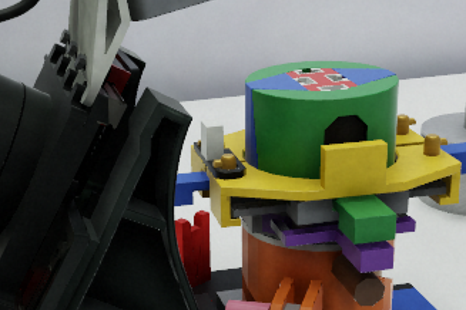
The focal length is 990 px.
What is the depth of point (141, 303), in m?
0.350
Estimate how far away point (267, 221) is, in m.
0.504
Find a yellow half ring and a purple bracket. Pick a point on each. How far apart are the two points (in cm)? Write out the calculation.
Yellow half ring: at (344, 181), depth ≈ 46.7 cm
Purple bracket: at (364, 259), depth ≈ 45.4 cm
Offset across the image ≈ 3.7 cm
Depth offset = 46.7 − 45.4 = 1.3 cm
Distance = √(offset across the image² + depth offset²) = √(3.7² + 1.3²) = 3.9 cm
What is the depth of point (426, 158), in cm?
49.9
